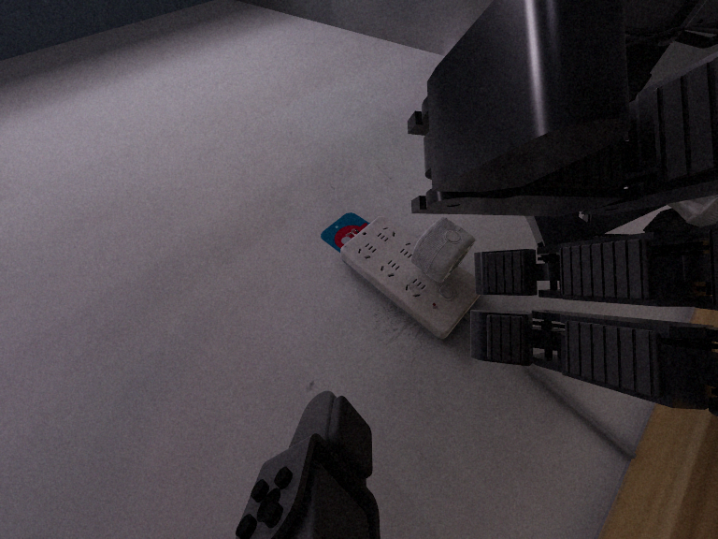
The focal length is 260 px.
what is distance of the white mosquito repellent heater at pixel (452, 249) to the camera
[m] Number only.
0.26
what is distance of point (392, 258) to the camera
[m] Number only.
0.35
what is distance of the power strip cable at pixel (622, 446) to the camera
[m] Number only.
0.24
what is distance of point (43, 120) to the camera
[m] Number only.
0.73
